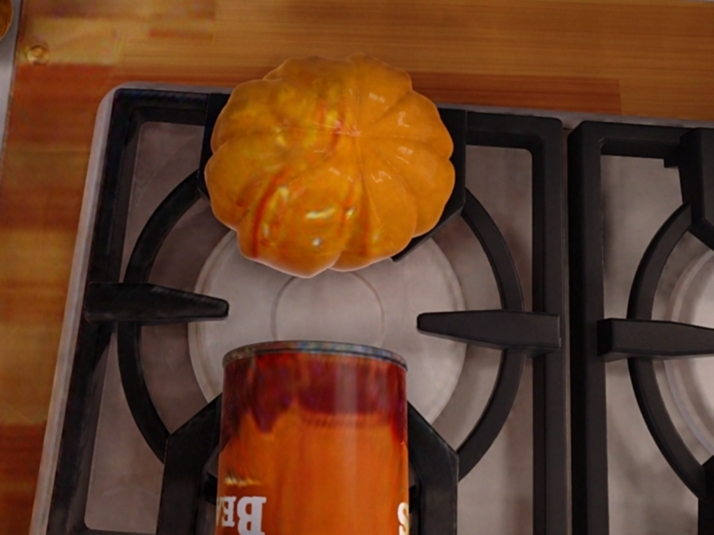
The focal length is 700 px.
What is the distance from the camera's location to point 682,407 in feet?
0.678

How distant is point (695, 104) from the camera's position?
0.804ft

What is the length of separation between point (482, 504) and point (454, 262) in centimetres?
7.1

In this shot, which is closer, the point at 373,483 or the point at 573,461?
the point at 373,483

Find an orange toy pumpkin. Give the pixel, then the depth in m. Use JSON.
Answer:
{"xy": [341, 198], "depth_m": 0.160}

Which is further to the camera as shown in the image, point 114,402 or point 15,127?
point 15,127

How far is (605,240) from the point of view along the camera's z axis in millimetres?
219

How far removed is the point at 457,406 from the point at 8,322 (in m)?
0.141

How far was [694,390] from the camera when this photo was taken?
0.204 metres

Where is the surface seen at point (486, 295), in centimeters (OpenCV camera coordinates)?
(3.9, 0.9, 21.3)

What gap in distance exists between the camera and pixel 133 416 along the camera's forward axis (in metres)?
0.188

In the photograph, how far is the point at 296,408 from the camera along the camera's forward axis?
5.81 inches

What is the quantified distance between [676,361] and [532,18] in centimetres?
12.9

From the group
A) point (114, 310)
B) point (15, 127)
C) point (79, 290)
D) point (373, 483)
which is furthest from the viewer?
point (15, 127)

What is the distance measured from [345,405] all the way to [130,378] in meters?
0.072

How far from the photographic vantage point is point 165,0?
24.7cm

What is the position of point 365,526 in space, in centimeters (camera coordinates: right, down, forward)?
(0.2, 5.3, 14.3)

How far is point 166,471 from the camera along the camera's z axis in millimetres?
180
